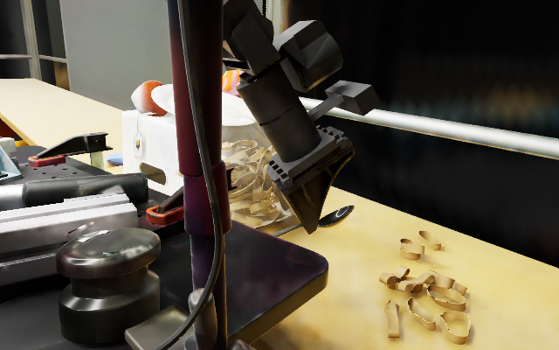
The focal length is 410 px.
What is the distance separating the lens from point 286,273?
1.106ft

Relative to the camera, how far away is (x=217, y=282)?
0.209 m

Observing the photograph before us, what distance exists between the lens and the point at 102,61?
6.978 ft

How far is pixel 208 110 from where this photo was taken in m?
0.182

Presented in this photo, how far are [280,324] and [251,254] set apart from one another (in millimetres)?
160

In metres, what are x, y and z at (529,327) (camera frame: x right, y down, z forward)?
(0.298, 0.181, 0.493)

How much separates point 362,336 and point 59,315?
1.076 feet

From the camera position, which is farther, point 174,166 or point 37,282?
point 174,166

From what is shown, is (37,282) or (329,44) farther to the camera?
(329,44)

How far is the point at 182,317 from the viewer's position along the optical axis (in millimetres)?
263

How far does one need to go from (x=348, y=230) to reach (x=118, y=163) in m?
0.644

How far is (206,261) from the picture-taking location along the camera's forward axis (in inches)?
8.02

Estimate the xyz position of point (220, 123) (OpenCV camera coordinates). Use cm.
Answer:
(-2.7, -2.3, 19.0)

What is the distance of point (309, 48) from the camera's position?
1.528ft

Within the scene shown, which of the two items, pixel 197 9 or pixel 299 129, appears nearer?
pixel 197 9

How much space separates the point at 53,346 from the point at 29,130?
1424 millimetres

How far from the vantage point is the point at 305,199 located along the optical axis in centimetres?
51.4
